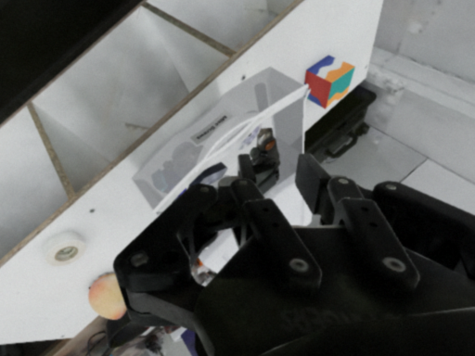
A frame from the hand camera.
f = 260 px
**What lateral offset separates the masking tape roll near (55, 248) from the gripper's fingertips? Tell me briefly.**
Best guess: 25.7 cm left.

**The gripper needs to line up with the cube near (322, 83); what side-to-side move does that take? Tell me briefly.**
Something like 14.6 cm right.

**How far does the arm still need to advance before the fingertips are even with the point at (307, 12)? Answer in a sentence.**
That'd be 30.8 cm.

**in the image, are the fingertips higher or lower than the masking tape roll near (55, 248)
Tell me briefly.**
In the image, the fingertips appear higher than the masking tape roll near (55, 248).

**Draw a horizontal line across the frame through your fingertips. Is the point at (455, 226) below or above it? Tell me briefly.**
The point at (455, 226) appears below the fingertips in the frame.

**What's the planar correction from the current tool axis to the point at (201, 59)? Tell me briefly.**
6.3 cm left and 4.4 cm up.

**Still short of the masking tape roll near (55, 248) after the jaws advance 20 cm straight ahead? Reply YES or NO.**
NO

